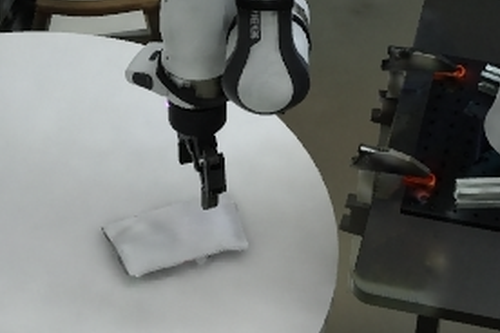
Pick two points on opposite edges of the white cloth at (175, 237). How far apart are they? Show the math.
Actual span ≈ 18.4 cm
Edge pixels: (116, 255), (239, 218)
Apparent span = √((239 − 116)² + (255 − 218)²) = 128 px
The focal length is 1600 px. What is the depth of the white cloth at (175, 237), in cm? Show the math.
Depth = focal length × actual span / apparent span = 1600 × 18.4 / 128 = 230.0 cm
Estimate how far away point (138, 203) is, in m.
2.304
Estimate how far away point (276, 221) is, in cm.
227.8
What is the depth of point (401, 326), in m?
3.090
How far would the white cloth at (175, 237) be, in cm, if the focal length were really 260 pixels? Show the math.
Depth = focal length × actual span / apparent span = 260 × 18.4 / 128 = 37.4 cm
